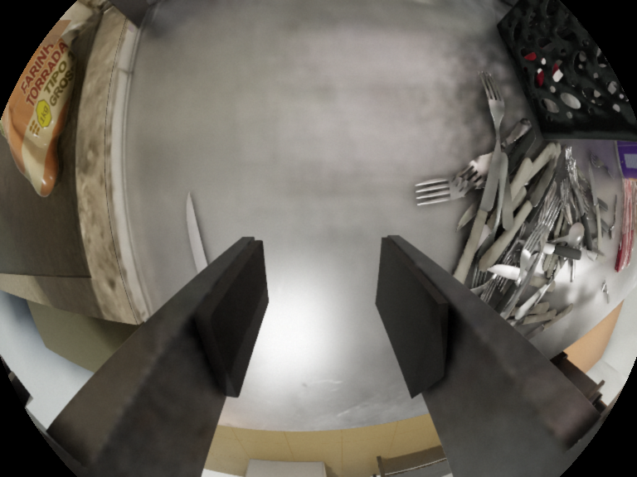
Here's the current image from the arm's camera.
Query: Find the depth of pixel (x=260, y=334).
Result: 23.8 cm
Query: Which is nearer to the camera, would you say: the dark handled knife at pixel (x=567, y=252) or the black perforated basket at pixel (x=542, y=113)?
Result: the black perforated basket
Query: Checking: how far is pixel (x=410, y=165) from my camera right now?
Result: 20.4 cm
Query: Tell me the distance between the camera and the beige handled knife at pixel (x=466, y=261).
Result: 21.1 cm
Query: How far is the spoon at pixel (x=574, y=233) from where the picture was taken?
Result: 19.2 cm
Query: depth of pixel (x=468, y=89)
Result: 18.6 cm
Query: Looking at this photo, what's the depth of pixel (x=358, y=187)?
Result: 20.9 cm
